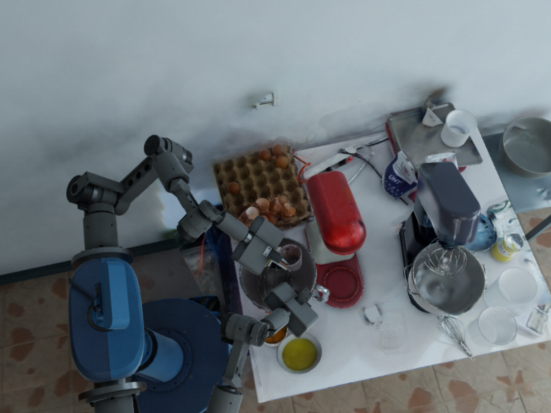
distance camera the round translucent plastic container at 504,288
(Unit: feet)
Around 5.3 ft

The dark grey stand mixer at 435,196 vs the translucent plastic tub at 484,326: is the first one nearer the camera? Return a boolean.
True

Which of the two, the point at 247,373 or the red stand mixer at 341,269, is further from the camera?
The point at 247,373

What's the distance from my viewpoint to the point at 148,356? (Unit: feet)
Around 5.5 ft

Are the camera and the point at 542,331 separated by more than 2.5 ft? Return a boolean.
True

